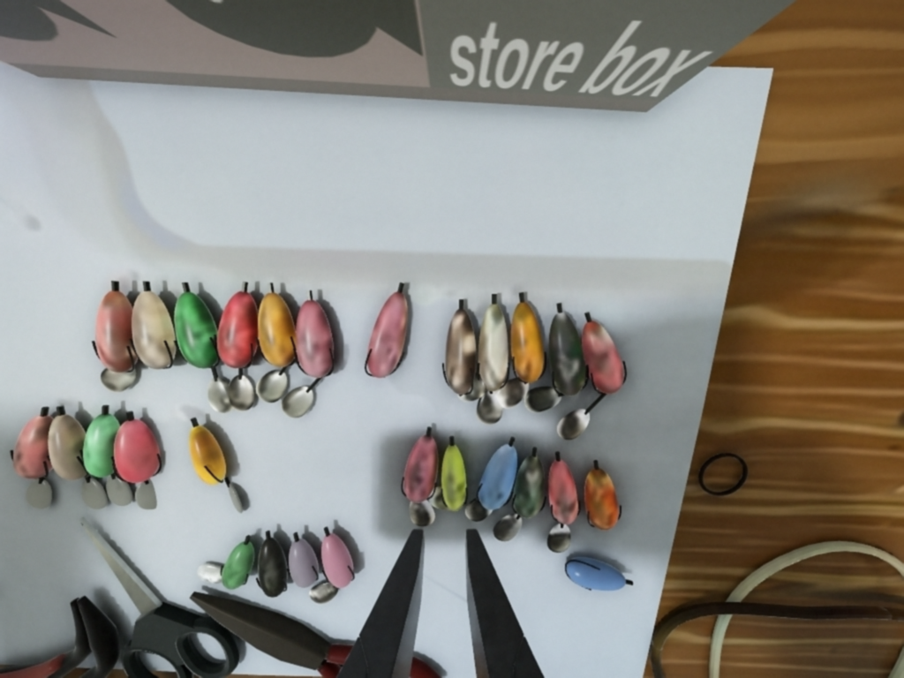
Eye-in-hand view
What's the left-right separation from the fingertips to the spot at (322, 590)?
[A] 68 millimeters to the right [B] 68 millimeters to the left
B
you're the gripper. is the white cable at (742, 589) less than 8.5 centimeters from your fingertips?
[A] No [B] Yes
A
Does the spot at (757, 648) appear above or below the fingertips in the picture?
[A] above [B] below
B
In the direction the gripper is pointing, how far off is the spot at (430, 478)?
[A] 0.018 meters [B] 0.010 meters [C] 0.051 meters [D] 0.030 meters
D
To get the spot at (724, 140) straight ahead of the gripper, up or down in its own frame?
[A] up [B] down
A
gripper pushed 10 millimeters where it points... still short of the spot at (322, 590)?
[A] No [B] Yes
B
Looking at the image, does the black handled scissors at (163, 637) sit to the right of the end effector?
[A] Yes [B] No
B
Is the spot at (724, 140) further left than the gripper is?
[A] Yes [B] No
B
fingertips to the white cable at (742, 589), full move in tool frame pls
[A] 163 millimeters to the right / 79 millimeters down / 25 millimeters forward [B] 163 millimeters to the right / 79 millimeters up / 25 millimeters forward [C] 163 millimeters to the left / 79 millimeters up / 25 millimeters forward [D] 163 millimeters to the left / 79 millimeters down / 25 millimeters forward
A
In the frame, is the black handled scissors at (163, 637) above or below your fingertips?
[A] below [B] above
A
